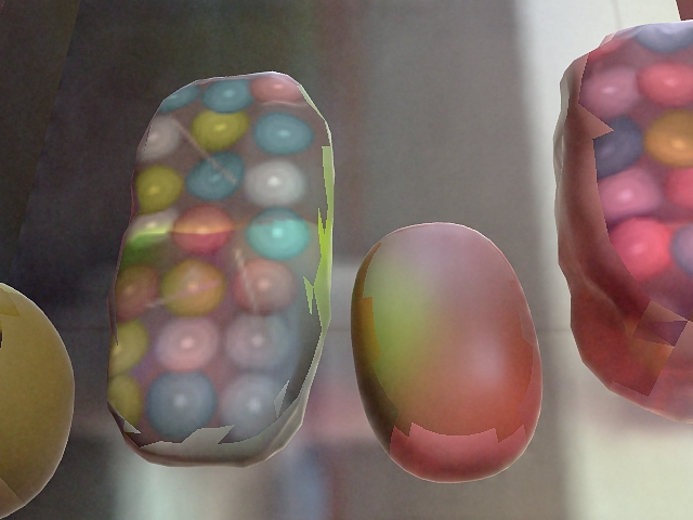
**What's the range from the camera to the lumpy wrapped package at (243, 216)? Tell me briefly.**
Looks like 8.8 inches.

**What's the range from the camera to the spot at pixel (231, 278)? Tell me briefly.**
Looks like 8.4 inches.

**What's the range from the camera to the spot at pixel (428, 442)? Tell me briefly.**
Looks like 7.5 inches.

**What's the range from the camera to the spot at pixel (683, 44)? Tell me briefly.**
Looks like 8.5 inches.

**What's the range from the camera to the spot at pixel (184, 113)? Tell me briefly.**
Looks like 9.6 inches.

